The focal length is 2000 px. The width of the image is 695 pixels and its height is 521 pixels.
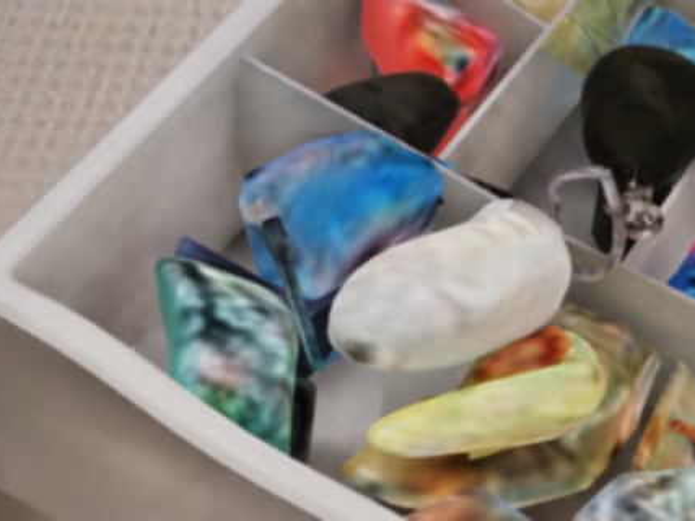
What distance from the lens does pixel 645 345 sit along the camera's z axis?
41.3cm

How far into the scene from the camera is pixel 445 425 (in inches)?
15.04

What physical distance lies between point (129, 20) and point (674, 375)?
45.2cm

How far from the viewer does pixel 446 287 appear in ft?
1.237

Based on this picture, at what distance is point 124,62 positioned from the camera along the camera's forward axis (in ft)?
2.601

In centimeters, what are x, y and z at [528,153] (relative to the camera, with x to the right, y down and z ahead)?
(4.3, -2.5, 47.4)

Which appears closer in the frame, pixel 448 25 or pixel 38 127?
pixel 448 25

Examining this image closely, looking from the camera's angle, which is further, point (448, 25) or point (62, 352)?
point (448, 25)

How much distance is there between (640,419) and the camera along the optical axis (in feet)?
1.387

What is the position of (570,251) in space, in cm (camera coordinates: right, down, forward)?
(4.6, -0.2, 40.8)

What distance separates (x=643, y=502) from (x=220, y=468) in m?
0.077

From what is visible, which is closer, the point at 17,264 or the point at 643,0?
the point at 17,264

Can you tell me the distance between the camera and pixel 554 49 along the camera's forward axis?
449 mm

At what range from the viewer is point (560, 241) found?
0.390 m

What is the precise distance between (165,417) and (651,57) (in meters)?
0.135

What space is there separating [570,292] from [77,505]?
110 mm

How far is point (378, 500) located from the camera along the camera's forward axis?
40.6cm
